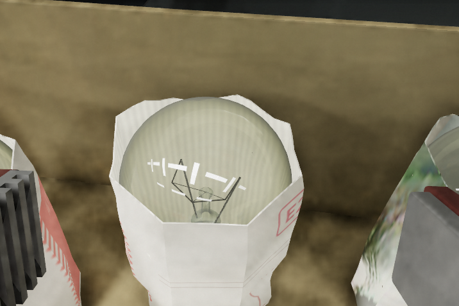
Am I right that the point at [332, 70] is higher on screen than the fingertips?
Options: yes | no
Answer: yes
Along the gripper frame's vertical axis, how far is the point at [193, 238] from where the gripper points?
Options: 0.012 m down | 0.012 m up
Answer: 0.012 m down
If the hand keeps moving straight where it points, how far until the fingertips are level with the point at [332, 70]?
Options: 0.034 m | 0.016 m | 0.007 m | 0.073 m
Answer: 0.073 m
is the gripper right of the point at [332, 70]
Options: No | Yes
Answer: No
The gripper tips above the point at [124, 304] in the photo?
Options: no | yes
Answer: yes
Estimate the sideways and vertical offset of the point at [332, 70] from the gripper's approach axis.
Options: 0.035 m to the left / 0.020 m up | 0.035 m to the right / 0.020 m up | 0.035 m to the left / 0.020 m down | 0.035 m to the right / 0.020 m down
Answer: 0.035 m to the right / 0.020 m up
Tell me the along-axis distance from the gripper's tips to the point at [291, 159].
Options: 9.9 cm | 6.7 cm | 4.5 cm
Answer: 4.5 cm
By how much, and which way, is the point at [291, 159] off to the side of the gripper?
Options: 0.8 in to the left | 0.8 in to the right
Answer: 0.8 in to the right
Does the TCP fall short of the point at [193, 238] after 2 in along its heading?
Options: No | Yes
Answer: No
